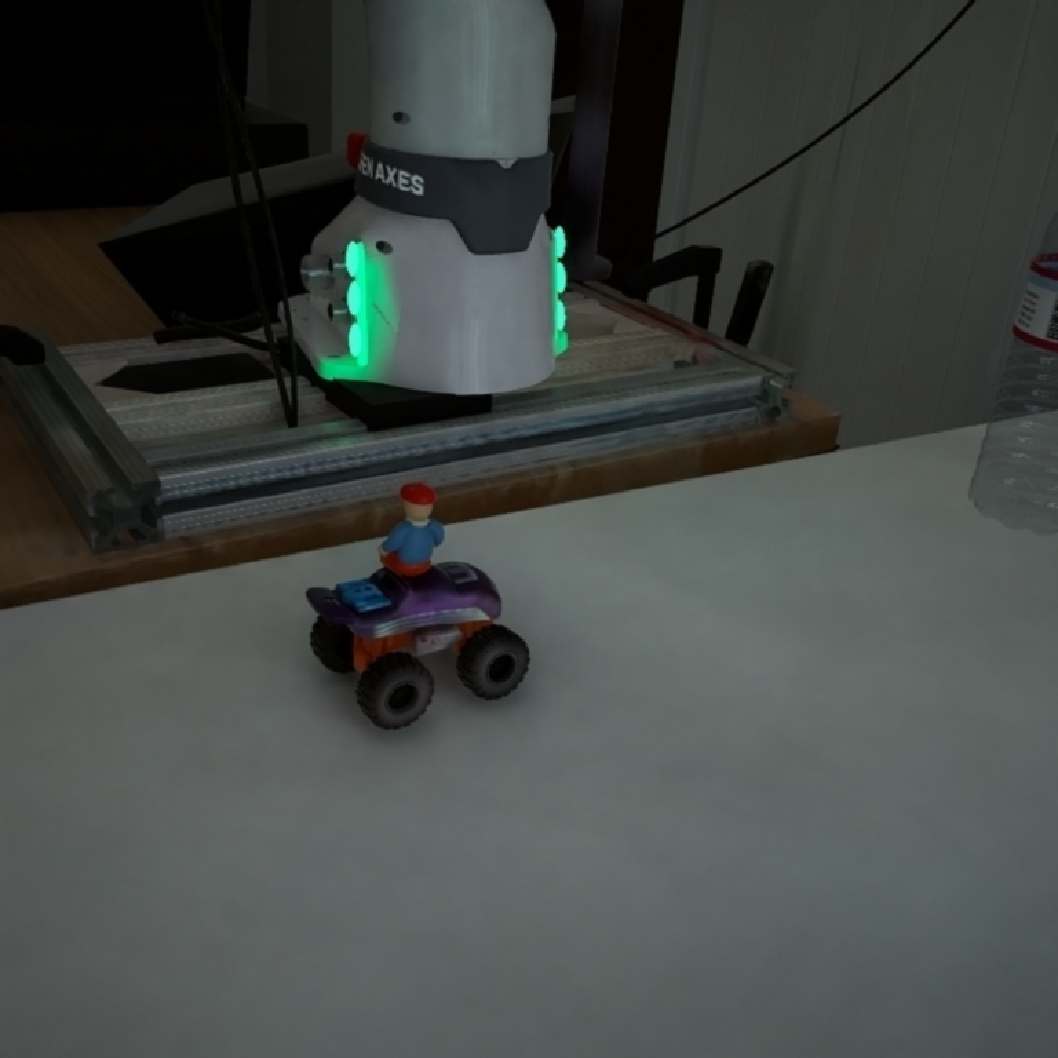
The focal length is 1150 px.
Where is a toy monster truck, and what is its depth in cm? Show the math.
Position in the image: (495, 653)
Edge pixels: (326, 666), (501, 614)
Apparent span = √((501 − 326)² + (666 − 614)²) = 183 px
Actual span ≈ 6.8 cm
Distance = focal length × actual span / apparent span = 1150 × 6.8 / 183 = 42.7 cm
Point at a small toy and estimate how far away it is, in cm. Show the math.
Position in the image: (418, 548)
Edge pixels: (399, 574), (431, 487)
Apparent span = √((431 − 399)² + (574 − 487)²) = 93 px
Actual span ≈ 3.4 cm
Distance = focal length × actual span / apparent span = 1150 × 3.4 / 93 = 42.0 cm
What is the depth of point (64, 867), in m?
0.34
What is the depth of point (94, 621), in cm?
46.1
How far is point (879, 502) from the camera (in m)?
0.63
